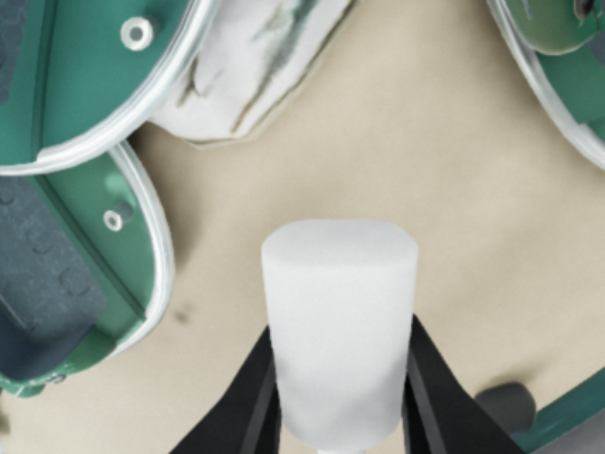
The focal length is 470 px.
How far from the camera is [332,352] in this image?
3.95 inches

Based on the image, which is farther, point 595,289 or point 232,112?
point 595,289

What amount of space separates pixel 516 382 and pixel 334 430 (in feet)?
0.534

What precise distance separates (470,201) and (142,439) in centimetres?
29.9

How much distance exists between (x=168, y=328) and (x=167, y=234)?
0.097m

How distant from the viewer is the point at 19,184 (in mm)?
177

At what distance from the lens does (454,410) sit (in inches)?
3.14

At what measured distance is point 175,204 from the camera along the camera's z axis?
21.0 centimetres

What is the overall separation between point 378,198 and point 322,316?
0.103 m

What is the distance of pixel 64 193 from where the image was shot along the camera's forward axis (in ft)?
0.584

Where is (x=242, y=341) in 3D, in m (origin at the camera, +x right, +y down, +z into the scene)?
(-0.033, 0.062, 0.247)

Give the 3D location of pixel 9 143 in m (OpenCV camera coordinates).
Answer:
(-0.088, -0.024, 0.120)

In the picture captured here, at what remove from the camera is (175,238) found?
0.720ft

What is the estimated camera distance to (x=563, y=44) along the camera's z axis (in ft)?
0.325

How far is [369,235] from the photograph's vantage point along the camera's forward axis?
0.101 m

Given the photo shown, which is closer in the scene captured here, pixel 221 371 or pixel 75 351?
pixel 75 351

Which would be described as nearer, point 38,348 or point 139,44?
point 139,44

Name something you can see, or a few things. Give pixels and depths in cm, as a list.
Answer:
- white glue bottle [332, 398]: 10.7 cm
